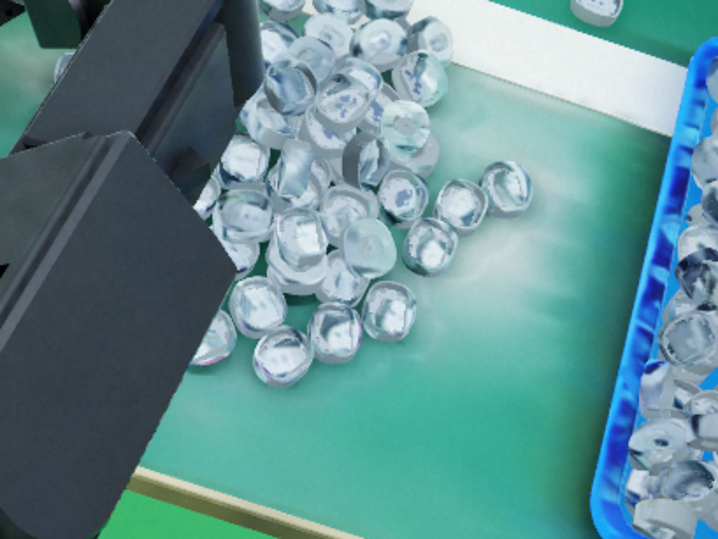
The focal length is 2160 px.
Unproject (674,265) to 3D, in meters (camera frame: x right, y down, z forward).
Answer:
(0.173, -0.002, 1.187)

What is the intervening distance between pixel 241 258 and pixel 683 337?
0.23m

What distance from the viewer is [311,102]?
1147 mm

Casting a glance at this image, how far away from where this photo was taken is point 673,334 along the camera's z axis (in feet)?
3.67

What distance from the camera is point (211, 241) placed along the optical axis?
0.85 m

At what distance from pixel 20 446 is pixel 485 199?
1.553 feet

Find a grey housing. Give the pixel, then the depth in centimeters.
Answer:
(408,208), 116.4 centimeters

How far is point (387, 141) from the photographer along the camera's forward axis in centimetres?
114.4

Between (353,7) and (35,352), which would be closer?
(35,352)

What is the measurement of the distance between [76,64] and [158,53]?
0.112 feet

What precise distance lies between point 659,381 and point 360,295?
160 millimetres

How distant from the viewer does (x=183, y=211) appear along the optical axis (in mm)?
838

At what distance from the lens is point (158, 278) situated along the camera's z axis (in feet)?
2.69

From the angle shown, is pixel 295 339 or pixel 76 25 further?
pixel 295 339

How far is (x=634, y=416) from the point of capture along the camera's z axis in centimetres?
111.1

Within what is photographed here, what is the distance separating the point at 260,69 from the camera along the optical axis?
38.34 inches

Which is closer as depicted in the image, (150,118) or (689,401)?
(150,118)

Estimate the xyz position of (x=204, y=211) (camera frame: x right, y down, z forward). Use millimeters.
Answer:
(-81, -30, 1130)
